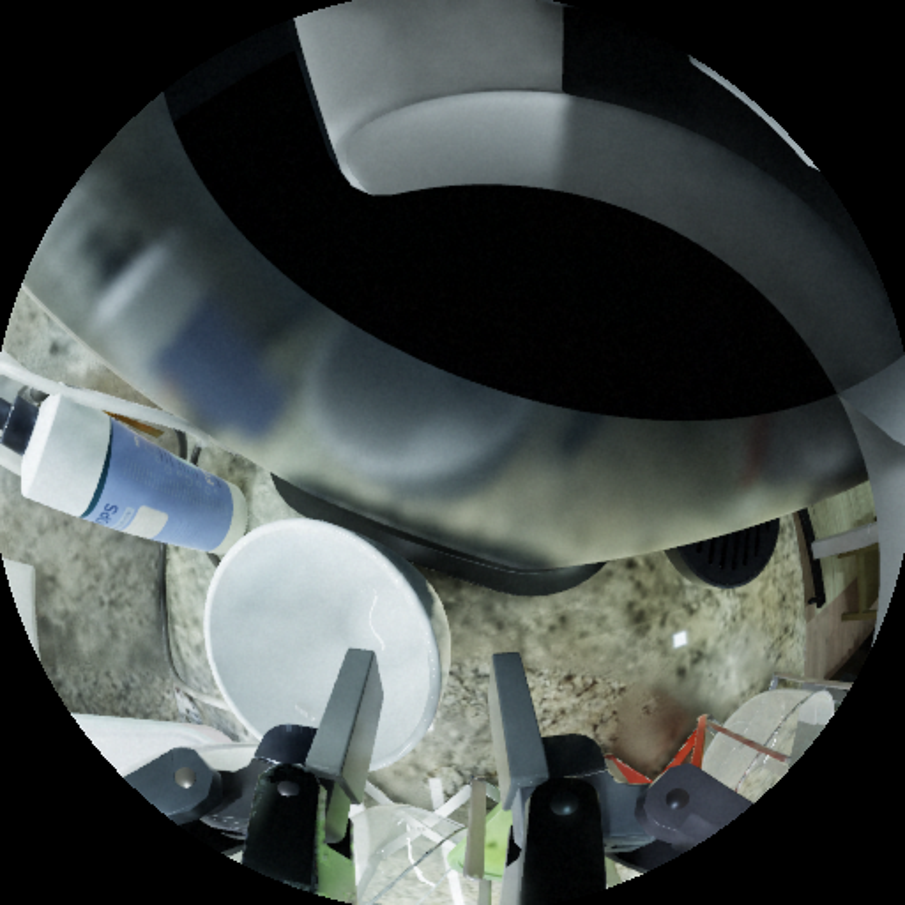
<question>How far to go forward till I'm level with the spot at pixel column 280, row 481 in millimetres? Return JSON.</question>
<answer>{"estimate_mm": 145}</answer>
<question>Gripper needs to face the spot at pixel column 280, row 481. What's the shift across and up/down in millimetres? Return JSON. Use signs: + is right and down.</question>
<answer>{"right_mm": -123, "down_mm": -16}</answer>
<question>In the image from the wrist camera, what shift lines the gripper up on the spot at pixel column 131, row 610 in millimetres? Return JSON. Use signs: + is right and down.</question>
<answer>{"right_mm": -272, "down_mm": 88}</answer>
